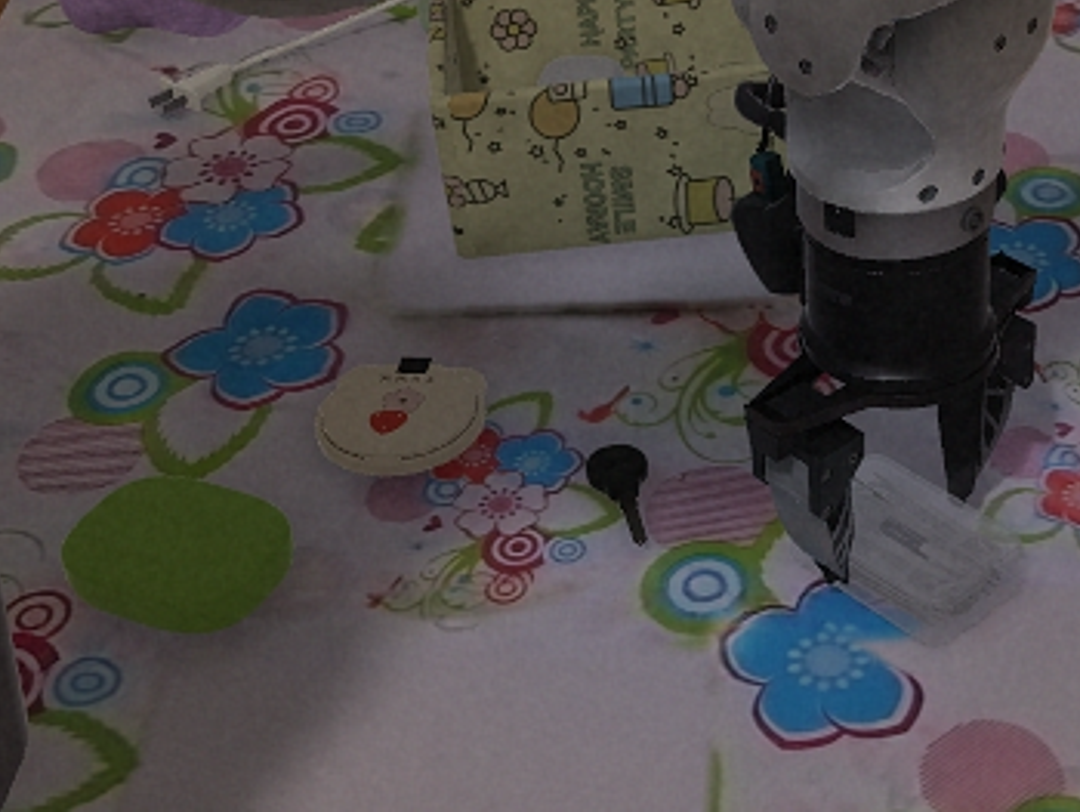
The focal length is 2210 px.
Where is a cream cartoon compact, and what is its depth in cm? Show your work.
Position in the image: (445, 421)
Edge pixels: (314, 416), (484, 416)
Apparent size = 484 - 314 = 170 px
Actual size: about 7.9 cm
Depth = focal length * actual size / apparent size = 2210 * 7.9 / 170 = 102.7 cm
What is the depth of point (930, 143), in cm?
80.7
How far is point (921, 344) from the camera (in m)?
0.834
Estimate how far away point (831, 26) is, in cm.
73.3
